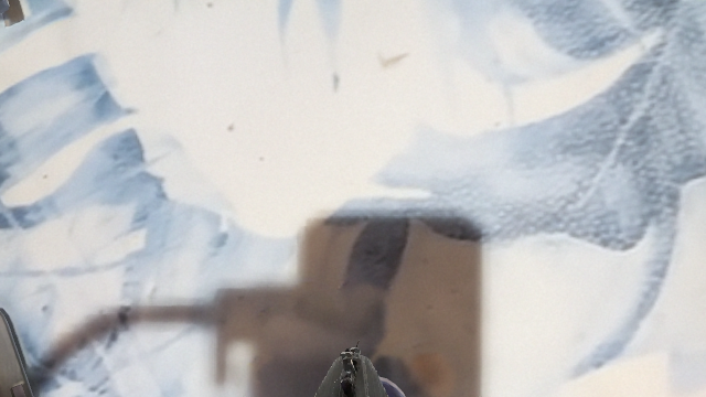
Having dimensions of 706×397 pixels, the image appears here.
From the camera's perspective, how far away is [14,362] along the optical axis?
4.71 inches

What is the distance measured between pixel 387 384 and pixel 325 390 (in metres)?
0.036

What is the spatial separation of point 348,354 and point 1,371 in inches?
3.73

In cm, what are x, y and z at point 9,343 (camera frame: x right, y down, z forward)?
(-9.0, 3.8, 12.0)

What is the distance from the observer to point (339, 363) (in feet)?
0.286

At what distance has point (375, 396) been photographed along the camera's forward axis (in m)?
0.074

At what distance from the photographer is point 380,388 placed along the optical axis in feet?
0.252

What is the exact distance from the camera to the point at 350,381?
74 millimetres

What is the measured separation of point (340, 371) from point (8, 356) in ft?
0.308

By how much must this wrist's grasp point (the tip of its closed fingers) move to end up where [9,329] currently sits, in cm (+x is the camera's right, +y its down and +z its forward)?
(-9.2, -0.2, 2.6)

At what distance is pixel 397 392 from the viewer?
107 mm

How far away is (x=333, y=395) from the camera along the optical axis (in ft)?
0.244

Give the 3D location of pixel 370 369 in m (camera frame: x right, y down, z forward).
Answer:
(0.003, 0.031, 0.084)

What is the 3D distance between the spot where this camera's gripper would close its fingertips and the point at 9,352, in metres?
0.092

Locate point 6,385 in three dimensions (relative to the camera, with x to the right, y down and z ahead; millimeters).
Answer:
(-87, 47, 115)

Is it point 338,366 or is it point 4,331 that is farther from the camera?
point 4,331

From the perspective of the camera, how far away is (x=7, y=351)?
0.390 feet

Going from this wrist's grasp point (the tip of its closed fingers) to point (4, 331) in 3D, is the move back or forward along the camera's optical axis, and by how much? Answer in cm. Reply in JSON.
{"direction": "forward", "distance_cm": 2.4}

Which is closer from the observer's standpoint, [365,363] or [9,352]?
[365,363]

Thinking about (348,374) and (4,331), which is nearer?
(348,374)

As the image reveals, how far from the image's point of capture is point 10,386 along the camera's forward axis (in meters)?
0.116

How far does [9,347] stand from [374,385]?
0.103 meters
